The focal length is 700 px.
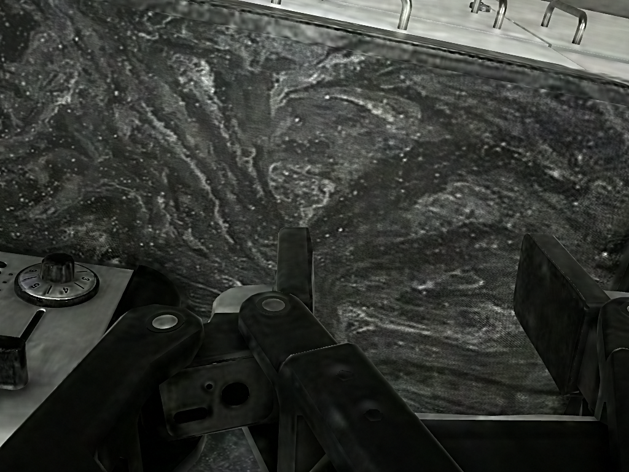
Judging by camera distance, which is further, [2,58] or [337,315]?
[337,315]

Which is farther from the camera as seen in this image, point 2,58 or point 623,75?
point 623,75

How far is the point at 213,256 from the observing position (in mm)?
497

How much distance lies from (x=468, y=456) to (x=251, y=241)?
1.332 ft

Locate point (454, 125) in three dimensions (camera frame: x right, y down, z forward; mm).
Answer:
(92, -72, 457)

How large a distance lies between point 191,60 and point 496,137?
20.2 centimetres

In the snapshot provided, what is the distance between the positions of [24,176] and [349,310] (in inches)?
9.62

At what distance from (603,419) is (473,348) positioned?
0.438 m

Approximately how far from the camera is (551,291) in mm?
150

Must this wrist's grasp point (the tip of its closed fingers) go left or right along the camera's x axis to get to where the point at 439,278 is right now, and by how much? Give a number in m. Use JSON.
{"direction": "right", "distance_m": 0.066}

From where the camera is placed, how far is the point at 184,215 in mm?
483

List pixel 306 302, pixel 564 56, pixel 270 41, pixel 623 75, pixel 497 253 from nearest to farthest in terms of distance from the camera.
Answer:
1. pixel 306 302
2. pixel 270 41
3. pixel 497 253
4. pixel 623 75
5. pixel 564 56

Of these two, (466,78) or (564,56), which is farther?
(564,56)

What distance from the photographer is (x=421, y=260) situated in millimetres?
500

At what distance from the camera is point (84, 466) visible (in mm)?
85

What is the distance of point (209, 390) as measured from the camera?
119mm

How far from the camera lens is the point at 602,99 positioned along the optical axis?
45.1 centimetres

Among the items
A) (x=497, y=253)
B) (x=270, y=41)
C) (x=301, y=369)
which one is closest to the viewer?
(x=301, y=369)

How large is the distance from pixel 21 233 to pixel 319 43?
244mm

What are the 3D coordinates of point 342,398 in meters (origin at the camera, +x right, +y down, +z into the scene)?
(0.004, 0.021, 0.092)

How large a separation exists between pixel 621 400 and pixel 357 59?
1.209 feet

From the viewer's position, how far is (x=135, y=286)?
1.550 feet

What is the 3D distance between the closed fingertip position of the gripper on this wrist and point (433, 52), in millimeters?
296

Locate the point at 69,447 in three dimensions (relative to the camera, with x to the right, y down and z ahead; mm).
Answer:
(-31, 27, 88)

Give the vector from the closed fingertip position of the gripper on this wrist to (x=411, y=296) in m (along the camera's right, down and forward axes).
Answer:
(0.047, 0.038, 0.339)

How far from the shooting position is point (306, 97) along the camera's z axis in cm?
44.8

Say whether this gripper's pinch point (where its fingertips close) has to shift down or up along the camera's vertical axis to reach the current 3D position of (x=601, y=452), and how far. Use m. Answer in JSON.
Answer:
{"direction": "down", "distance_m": 0.023}
